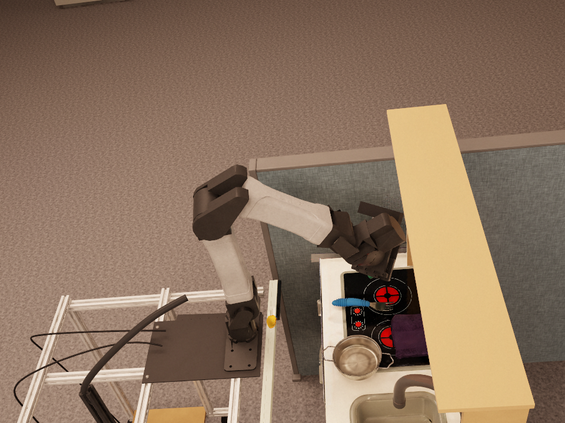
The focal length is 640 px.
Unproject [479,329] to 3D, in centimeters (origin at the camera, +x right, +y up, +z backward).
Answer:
(26.2, -15.7, -84.8)

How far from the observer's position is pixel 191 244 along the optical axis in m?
2.58

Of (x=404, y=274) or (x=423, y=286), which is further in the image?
(x=404, y=274)

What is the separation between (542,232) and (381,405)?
2.133 ft

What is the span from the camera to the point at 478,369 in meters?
0.81

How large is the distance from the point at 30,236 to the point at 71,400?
90.5 centimetres

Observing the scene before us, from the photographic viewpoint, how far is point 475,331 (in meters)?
0.85

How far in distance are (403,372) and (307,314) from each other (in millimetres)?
569

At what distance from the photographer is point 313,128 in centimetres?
305.2

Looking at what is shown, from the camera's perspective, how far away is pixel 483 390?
0.78 meters

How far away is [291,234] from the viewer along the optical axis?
1.62 meters

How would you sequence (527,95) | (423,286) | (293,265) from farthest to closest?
(527,95) > (293,265) > (423,286)

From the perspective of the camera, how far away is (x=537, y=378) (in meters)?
1.95

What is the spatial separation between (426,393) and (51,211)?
2.11m

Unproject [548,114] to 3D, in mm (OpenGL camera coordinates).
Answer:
(1203, 438, -2886)

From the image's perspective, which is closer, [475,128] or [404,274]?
[404,274]

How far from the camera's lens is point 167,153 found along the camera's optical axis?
306.2 cm
